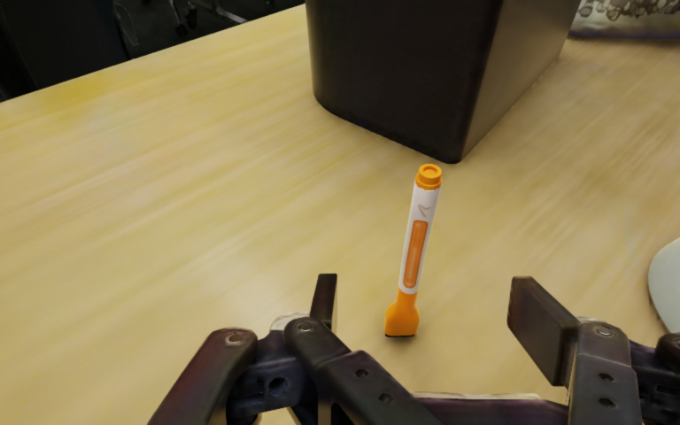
Prompt: I need to know which is nearer the camera, the marker at (429,179) or point (46,403).
Response: marker at (429,179)

Prompt: How far is point (331,167) from me, looking through this camera, in millimeters? Digits only.
Response: 353

Prompt: Tell me if point (42,143) is farther away than point (323,405). True or false?
Response: true

